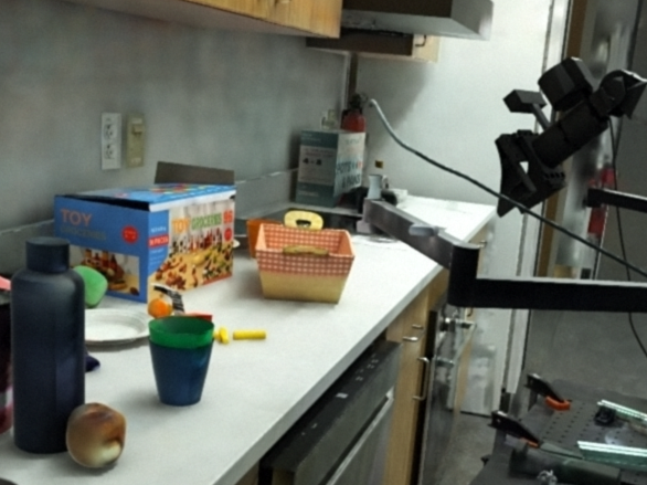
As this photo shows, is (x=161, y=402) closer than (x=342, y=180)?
Yes

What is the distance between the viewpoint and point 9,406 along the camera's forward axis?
921mm

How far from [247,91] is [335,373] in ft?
4.408

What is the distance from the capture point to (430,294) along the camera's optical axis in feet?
6.880

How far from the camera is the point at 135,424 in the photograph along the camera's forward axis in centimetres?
97.1

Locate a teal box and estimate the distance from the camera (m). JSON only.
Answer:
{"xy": [338, 175], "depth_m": 2.754}

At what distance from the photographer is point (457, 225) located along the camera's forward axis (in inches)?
103.02

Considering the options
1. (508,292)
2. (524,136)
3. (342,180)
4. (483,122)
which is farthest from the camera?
(483,122)

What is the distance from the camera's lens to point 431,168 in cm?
327.1

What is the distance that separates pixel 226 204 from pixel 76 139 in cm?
30.6

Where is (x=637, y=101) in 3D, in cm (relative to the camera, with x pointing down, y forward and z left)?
(-20.0, 117.6, -44.4)

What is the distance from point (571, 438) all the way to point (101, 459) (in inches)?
30.82

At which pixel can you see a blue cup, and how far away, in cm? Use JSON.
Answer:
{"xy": [182, 373], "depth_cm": 101.4}

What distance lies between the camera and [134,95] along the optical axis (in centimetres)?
183.9

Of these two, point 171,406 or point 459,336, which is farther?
point 459,336

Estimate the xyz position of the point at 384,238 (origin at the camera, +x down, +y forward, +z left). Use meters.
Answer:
(-0.011, 2.268, -0.167)

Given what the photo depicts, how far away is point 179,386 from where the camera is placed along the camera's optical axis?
1020 millimetres

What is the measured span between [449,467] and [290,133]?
127.3 centimetres

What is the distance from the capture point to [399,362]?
1.570m
